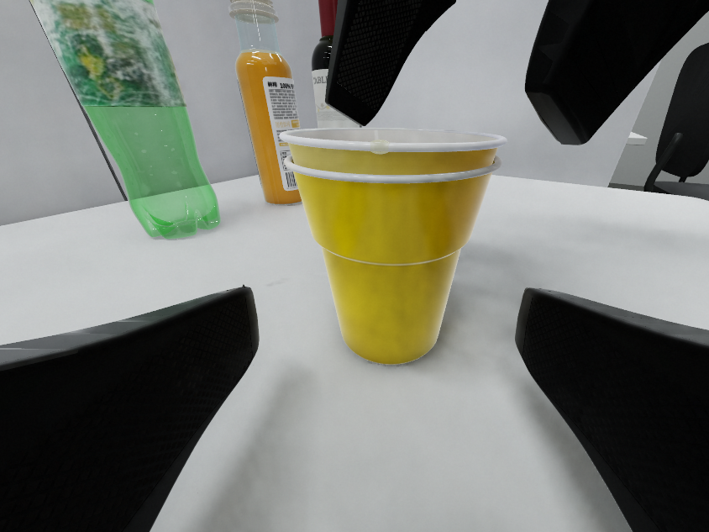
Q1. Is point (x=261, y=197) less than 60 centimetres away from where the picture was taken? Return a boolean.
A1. true

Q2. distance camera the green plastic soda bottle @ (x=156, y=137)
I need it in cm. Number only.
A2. 20.9

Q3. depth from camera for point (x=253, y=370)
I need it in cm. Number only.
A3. 11.8

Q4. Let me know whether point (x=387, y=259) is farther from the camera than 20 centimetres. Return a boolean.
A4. false

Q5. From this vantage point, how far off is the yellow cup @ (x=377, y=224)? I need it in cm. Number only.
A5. 7.1

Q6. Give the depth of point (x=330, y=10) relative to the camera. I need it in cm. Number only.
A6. 30.2

